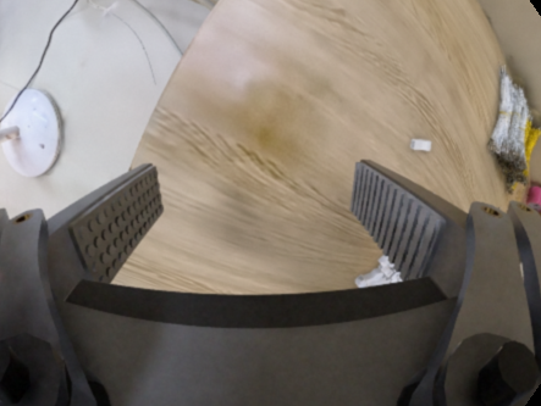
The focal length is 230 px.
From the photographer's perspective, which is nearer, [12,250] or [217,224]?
[12,250]

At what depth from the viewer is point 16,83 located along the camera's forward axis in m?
0.480

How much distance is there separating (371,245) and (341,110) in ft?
0.512

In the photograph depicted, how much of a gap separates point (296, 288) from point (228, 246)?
3.79 inches

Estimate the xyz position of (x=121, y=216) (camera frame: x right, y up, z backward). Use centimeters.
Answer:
(-4.6, -0.4, -6.2)

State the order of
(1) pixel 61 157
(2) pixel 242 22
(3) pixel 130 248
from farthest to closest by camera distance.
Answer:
1. (1) pixel 61 157
2. (2) pixel 242 22
3. (3) pixel 130 248

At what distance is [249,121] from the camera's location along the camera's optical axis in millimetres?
162

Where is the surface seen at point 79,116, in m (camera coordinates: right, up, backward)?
(-0.749, 0.346, -0.666)

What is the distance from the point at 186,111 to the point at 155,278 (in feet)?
0.505

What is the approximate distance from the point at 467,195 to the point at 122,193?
0.414 m

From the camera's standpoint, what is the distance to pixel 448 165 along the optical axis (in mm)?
237

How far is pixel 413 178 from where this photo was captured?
22.7cm

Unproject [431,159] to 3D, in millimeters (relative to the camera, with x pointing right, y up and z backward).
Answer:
(187, 49, -224)

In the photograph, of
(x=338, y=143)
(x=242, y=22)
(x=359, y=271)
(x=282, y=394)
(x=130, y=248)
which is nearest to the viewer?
(x=282, y=394)

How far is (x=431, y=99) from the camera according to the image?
0.631 ft

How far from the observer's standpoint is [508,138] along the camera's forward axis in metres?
0.229

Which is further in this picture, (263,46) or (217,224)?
(217,224)

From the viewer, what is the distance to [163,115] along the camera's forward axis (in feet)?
0.470

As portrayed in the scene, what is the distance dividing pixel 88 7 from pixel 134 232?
43.15 inches

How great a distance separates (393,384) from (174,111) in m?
0.171

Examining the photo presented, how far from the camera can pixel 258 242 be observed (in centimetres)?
20.7

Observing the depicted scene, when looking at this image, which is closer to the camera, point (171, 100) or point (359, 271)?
point (171, 100)

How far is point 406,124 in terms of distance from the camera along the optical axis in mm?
197
